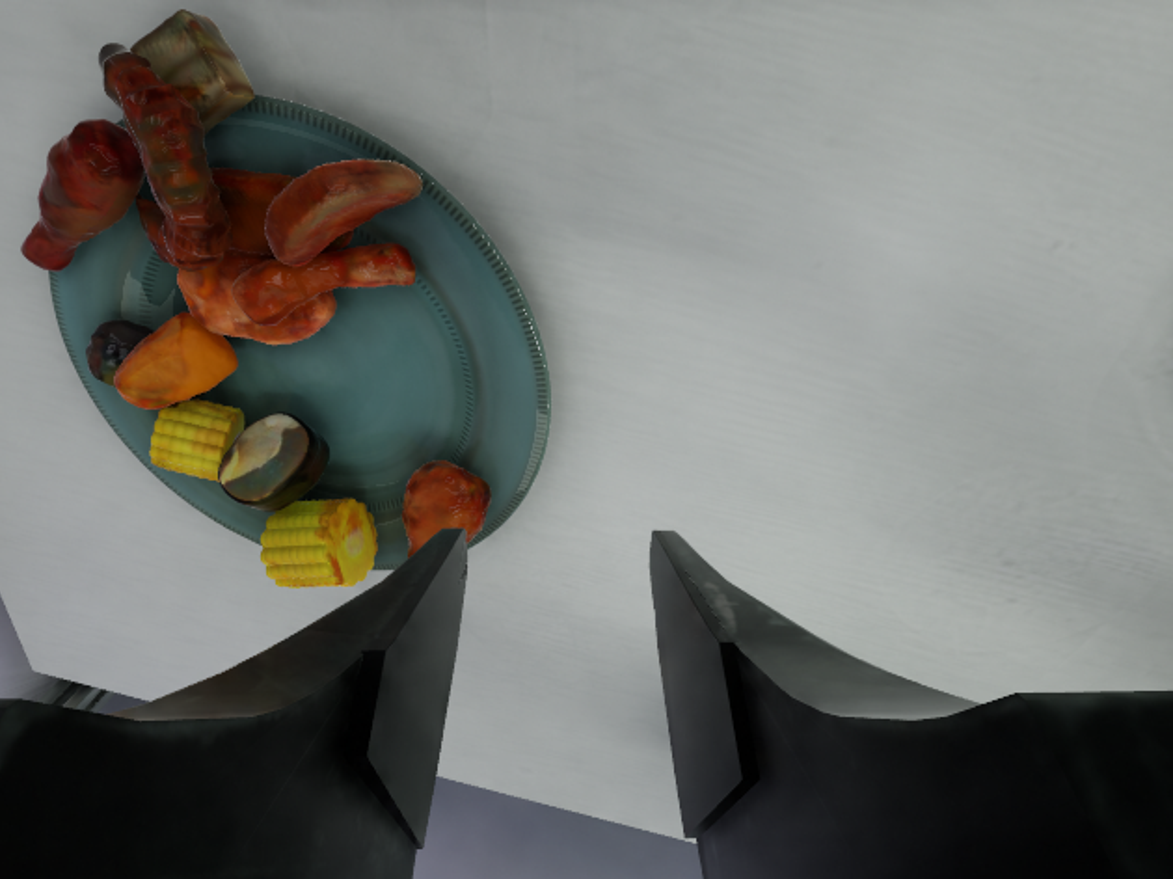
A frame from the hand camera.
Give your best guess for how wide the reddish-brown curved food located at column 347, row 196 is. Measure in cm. I'd say 2.6 centimeters.
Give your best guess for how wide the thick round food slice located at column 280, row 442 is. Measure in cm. I'd say 4.6 centimeters.
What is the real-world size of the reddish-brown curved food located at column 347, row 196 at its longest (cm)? It comes to about 5.1 centimeters.
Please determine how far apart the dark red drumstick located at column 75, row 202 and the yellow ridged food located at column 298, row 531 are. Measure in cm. Best guess: 15.1 centimeters.
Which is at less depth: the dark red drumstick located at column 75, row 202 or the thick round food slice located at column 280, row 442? Should be the dark red drumstick.
